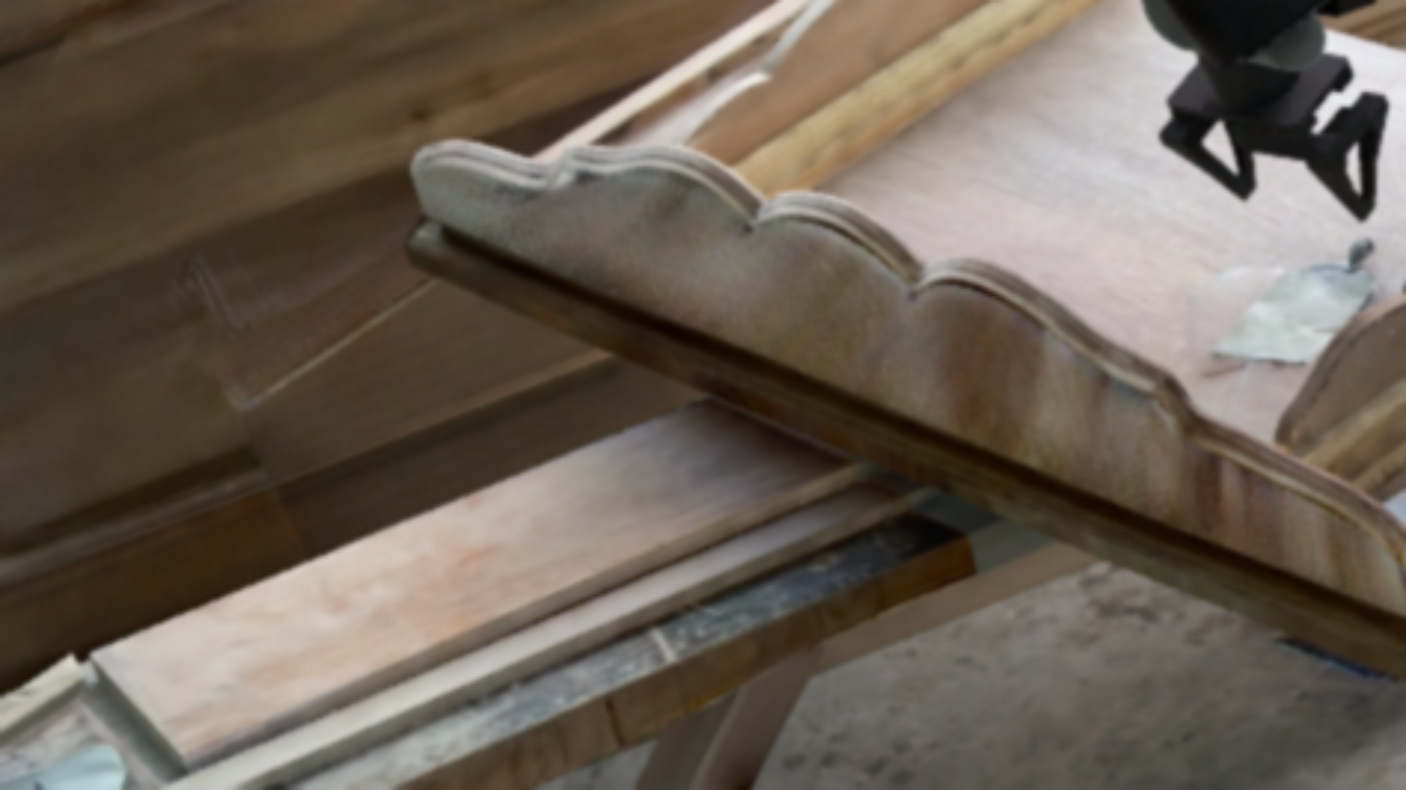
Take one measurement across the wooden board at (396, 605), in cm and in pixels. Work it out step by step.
Actual size ≈ 46.5 cm
Opposite edges: (134, 715), (808, 433)
Apparent size = √((808 − 134)² + (715 − 433)²) = 731 px
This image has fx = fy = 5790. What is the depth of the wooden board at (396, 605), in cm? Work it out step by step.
Distance = focal length × actual size / apparent size = 5790 × 46.5 / 731 = 368.3 cm
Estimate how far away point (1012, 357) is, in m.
3.536
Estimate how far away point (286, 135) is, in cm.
441.4
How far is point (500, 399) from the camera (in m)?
4.456
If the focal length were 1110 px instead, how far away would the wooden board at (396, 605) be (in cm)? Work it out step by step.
Distance = focal length × actual size / apparent size = 1110 × 46.5 / 731 = 70.6 cm
